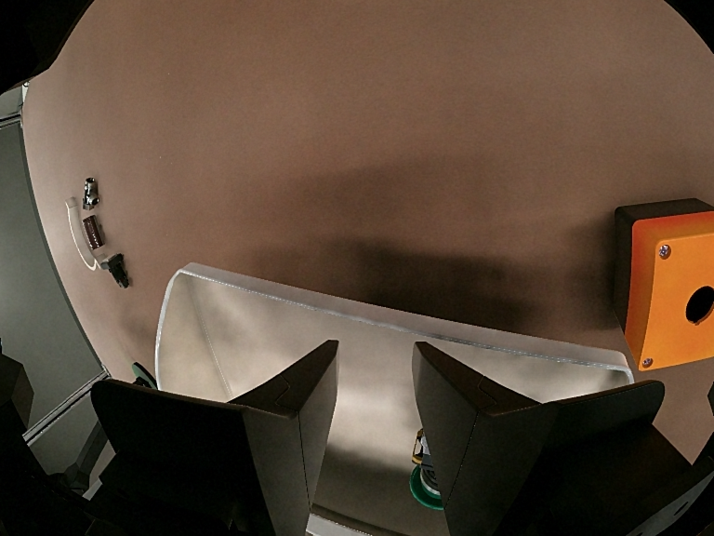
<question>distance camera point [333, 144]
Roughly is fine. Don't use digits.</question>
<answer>twenty-one centimetres</answer>
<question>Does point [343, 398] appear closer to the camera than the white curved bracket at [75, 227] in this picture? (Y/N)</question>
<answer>Y</answer>
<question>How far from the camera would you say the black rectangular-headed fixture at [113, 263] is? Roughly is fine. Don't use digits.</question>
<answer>forty-two centimetres</answer>
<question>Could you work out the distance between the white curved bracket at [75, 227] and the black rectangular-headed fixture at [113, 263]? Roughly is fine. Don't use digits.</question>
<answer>twenty-five centimetres</answer>
